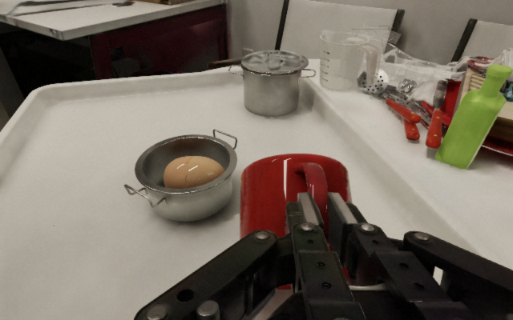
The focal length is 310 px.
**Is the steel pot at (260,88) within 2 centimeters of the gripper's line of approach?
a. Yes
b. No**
b.

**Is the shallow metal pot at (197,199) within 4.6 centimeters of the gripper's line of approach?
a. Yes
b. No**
b.

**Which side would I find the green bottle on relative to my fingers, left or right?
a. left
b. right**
b.

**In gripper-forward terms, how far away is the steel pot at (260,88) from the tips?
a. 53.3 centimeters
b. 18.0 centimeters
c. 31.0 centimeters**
c.

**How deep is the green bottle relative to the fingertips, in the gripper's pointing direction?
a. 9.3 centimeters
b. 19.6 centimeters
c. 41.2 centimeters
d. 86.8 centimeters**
b.

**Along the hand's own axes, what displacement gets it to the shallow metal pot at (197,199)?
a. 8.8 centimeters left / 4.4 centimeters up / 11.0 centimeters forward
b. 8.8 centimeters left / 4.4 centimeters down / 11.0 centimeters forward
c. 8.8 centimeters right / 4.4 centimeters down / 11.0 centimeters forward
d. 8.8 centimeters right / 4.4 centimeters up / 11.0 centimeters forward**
b.

